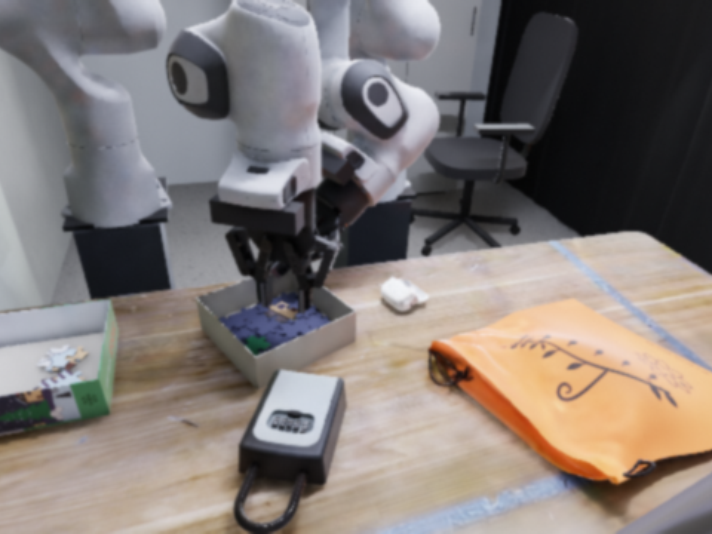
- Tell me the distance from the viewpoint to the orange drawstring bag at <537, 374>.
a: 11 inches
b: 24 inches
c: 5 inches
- b
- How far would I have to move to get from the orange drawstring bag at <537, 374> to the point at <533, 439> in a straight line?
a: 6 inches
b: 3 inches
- b
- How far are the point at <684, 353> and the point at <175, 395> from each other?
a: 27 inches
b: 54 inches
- a
